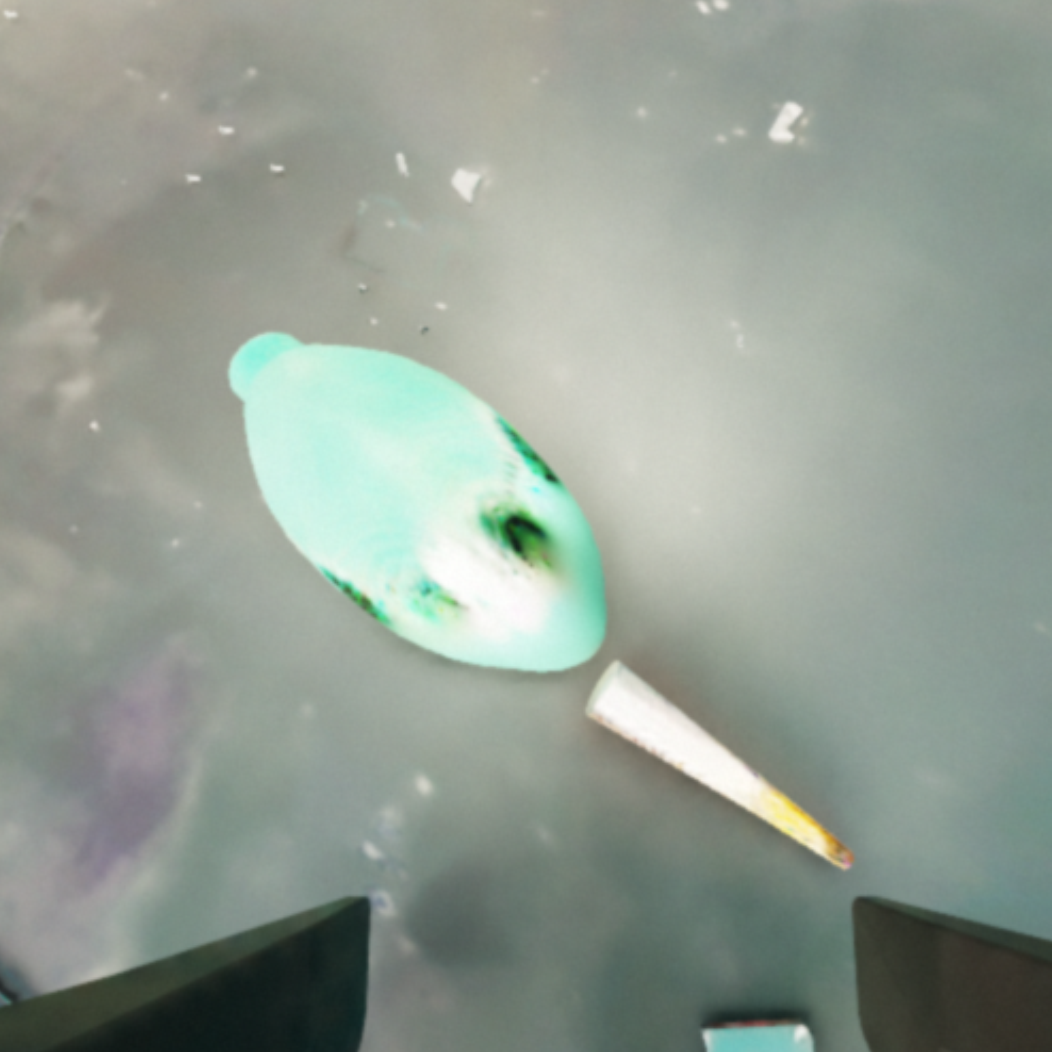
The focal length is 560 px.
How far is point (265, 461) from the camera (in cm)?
11.3
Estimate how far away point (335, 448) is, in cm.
10.5
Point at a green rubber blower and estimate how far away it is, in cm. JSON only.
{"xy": [471, 576], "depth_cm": 10.8}
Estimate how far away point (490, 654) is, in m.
0.121
